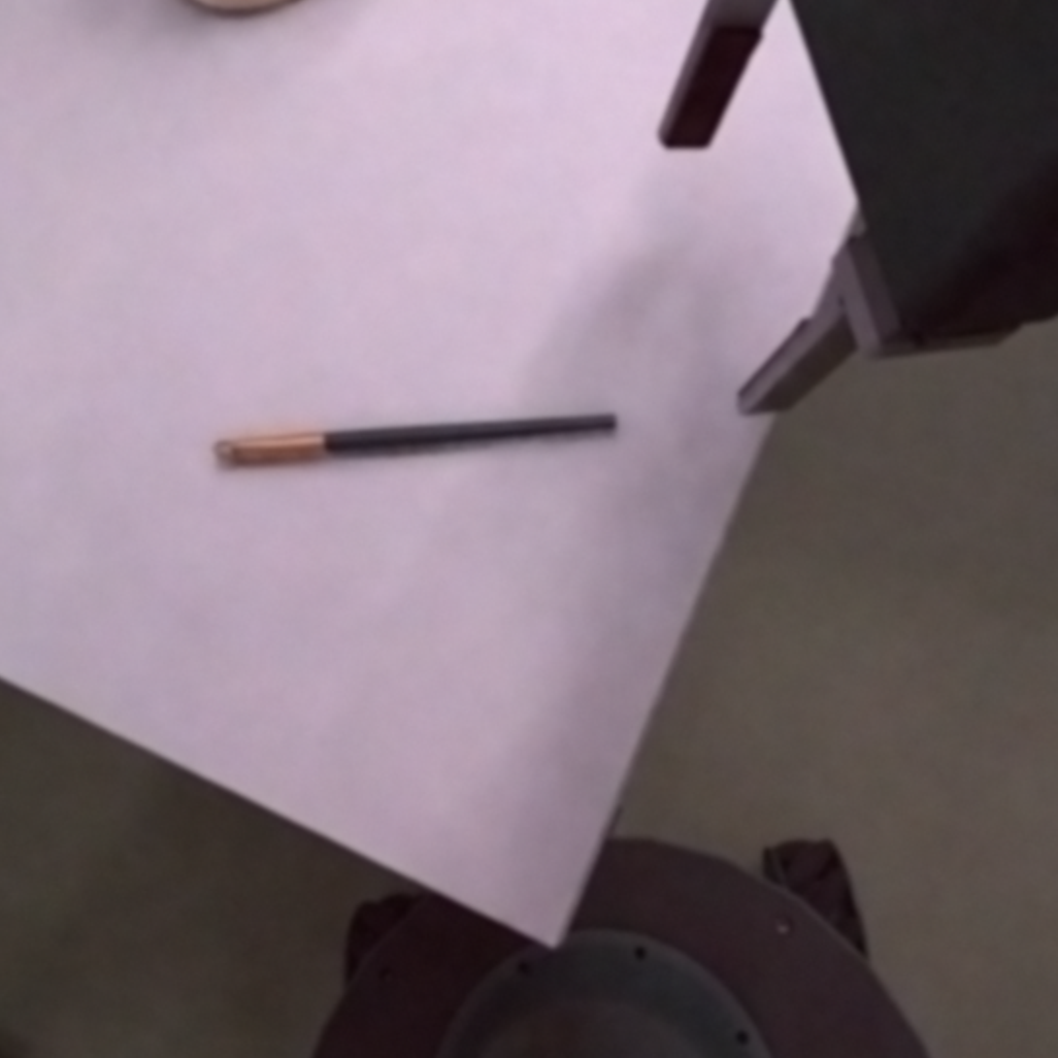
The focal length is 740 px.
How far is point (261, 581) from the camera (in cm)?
25.8
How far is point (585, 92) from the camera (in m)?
0.316
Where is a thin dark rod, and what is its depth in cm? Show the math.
Position in the image: (437, 433)
Endpoints: (213, 450), (616, 421)
Apparent size = sqrt((616 - 213)^2 + (450 - 421)^2) = 404 px
True size: about 14.5 cm
Depth = focal length * true size / apparent size = 740 * 14.5 / 404 = 26.6 cm
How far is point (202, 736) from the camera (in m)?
0.241
